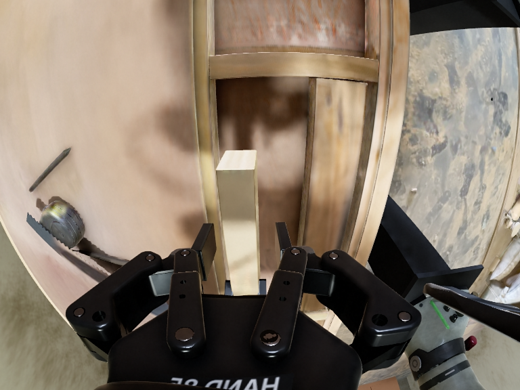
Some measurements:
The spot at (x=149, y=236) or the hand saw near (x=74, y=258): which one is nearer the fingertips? It would be the spot at (x=149, y=236).
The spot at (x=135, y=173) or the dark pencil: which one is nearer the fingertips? It would be the spot at (x=135, y=173).
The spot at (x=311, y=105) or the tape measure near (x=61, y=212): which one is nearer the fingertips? It would be the spot at (x=311, y=105).
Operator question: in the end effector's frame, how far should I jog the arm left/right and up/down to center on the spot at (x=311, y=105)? Aligning the claw with the spot at (x=311, y=105) in the tool frame takes 6.3 cm to the right and 9.3 cm up.
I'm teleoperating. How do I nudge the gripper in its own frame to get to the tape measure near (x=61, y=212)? It's 25.0 cm to the left, 2.0 cm down and 7.4 cm forward.
